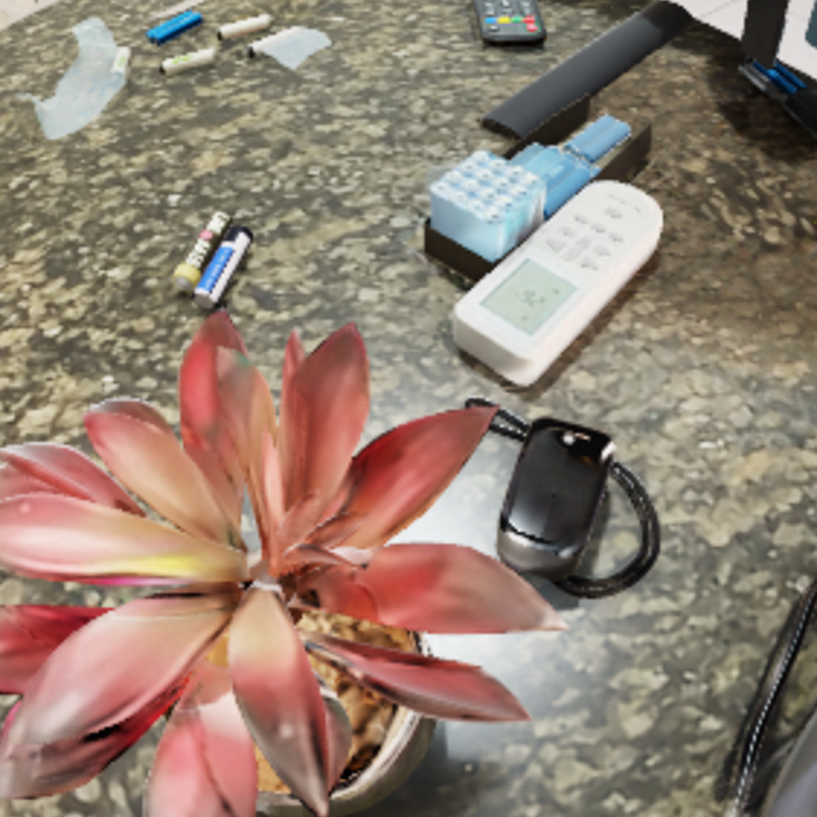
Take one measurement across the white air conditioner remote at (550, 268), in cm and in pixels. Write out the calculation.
True span ≈ 4.8 cm
Edges: (523, 243), (598, 313)
Apparent span = sqrt((598 - 523)^2 + (313 - 243)^2) = 103 px
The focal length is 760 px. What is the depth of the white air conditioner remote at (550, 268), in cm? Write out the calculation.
Depth = focal length * true span / apparent span = 760 * 4.8 / 103 = 35.4 cm
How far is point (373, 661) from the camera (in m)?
0.137
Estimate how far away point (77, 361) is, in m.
0.353
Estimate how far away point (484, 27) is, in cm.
50.3
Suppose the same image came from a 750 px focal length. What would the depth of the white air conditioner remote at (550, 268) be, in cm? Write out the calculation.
Depth = focal length * true span / apparent span = 750 * 4.8 / 103 = 35.0 cm
